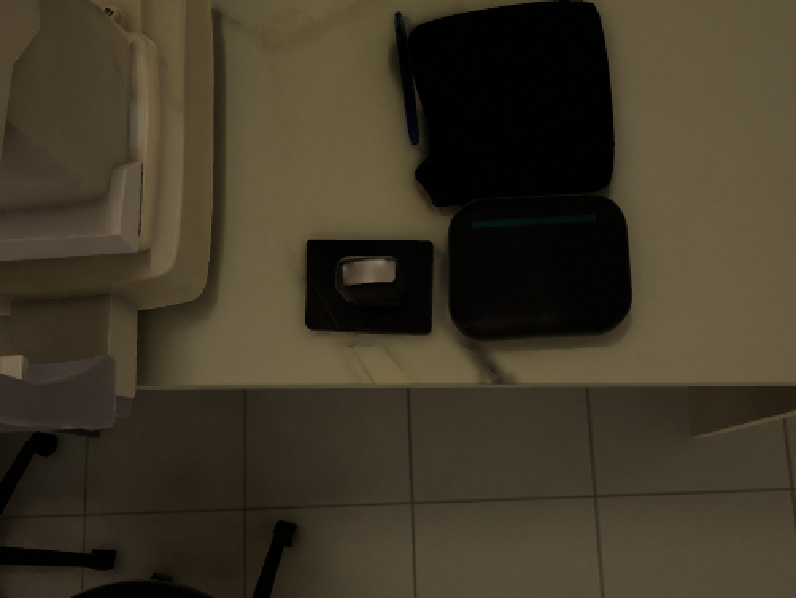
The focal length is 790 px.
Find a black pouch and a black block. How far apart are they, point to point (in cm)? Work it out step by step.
Black pouch: at (536, 121), depth ≈ 78.0 cm
Black block: at (383, 279), depth ≈ 70.9 cm
Offset in the image plane ≈ 21.9 cm
Depth offset = 78.0 - 70.9 = 7.1 cm
Straight-line distance = sqrt(offset in the image plane^2 + depth offset^2) = sqrt(21.9^2 + 7.1^2) = 23.0 cm
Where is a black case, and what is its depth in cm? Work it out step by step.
Position in the image: (507, 245)
Edges: (448, 272), (630, 262)
Span in pixels = sqrt((630 - 448)^2 + (272 - 262)^2) = 182 px
Real span ≈ 16.6 cm
Depth = focal length * real span / span in pixels = 790 * 16.6 / 182 = 72.1 cm
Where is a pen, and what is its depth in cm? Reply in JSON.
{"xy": [404, 70], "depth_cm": 82.1}
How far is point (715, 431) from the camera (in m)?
1.378
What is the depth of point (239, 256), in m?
0.814
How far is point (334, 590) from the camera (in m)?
1.551
